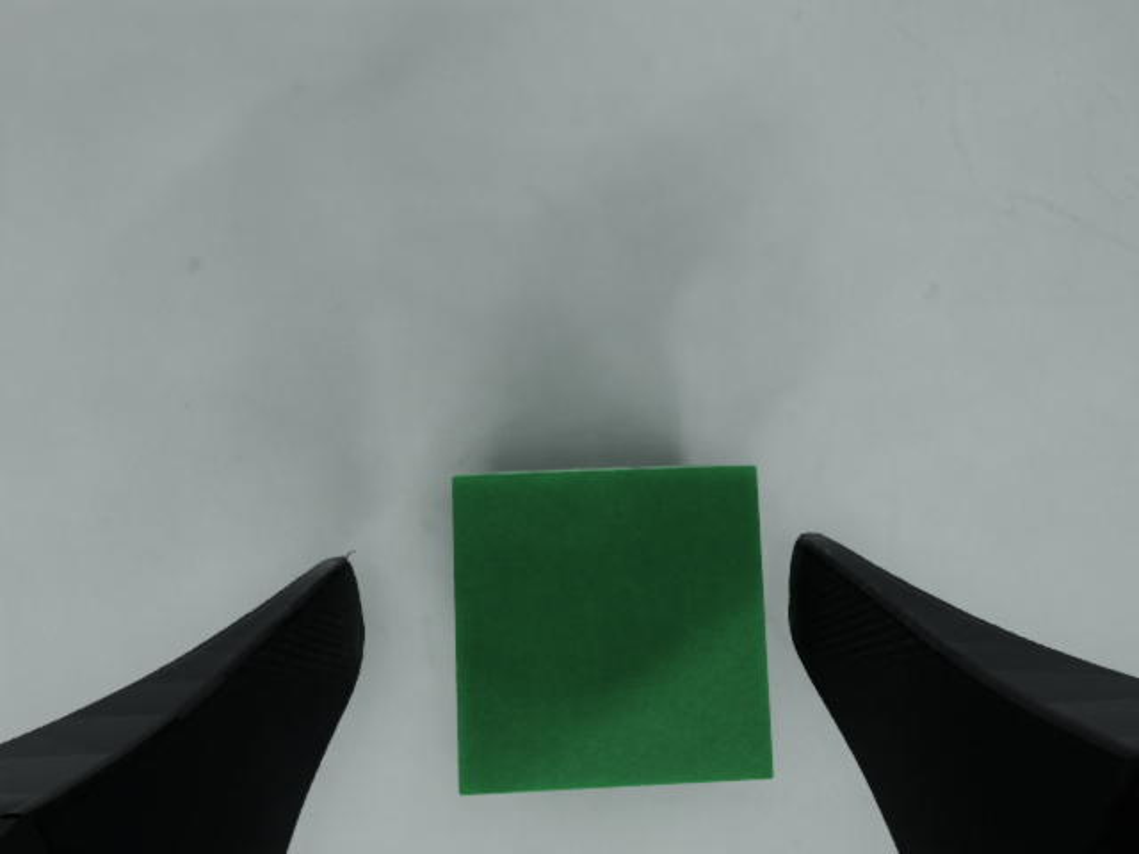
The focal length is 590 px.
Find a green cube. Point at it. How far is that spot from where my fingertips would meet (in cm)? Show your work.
Where the fingertips would meet: pixel (575, 598), depth ≈ 11.8 cm
Green cube: pixel (561, 687), depth ≈ 9.3 cm
Forward = object depth − fingertip depth = 9.3 − 11.8 = -2.5 cm
Right of the fingertips ≈ -0.2 cm
Down from the fingertips ≈ 0.7 cm
Distance = √(forward² + right² + down²) = √((-2.5)² + (-0.2)² + 0.7²) = 2.6 cm
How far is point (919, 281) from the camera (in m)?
0.152
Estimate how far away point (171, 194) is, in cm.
14.7
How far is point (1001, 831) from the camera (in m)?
0.064
